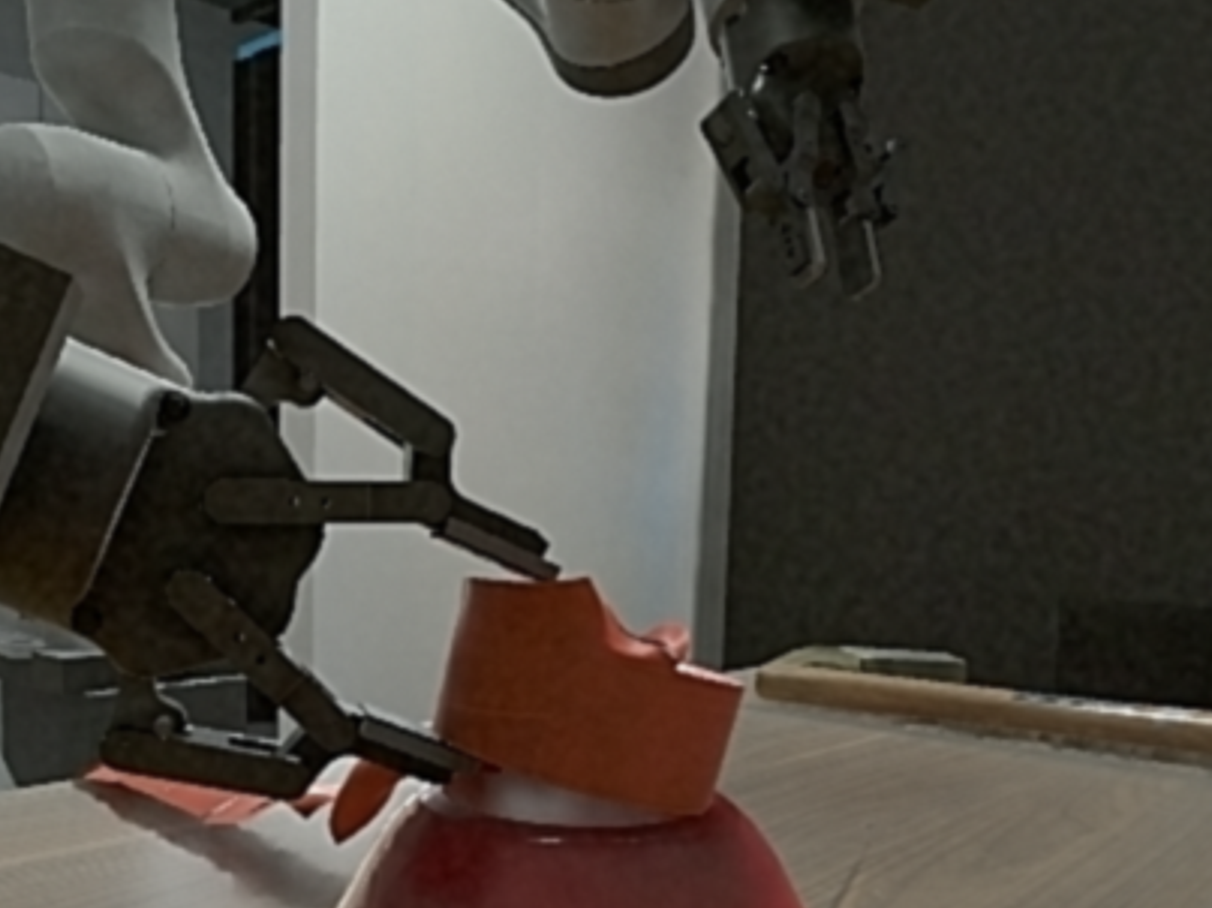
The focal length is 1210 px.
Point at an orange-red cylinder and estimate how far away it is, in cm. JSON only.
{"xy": [669, 738], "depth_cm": 33.5}
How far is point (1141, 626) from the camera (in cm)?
192.2
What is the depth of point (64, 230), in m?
0.844
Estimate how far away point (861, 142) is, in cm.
67.5
